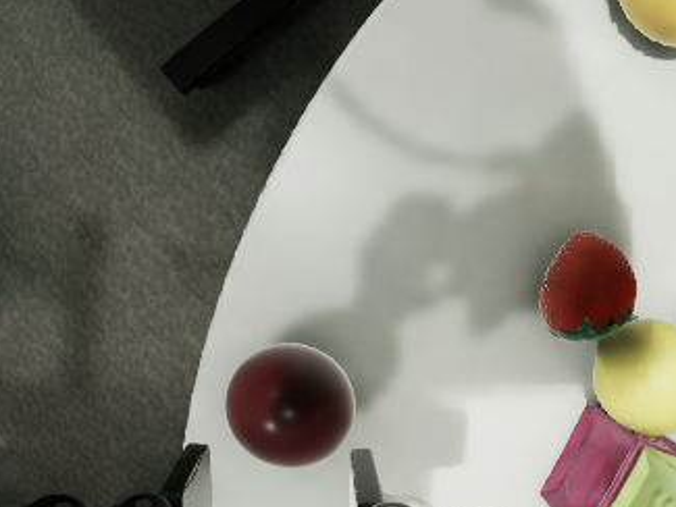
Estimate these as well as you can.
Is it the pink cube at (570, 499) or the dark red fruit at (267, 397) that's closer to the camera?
The dark red fruit.
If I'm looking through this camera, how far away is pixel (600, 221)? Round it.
Roughly 25 cm.
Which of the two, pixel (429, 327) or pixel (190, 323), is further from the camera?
Pixel (190, 323).
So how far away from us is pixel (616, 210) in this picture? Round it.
Roughly 25 cm.
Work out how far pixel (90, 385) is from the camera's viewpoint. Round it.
Roughly 99 cm.
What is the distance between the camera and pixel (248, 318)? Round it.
Roughly 25 cm.
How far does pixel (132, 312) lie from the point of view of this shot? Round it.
Roughly 98 cm.
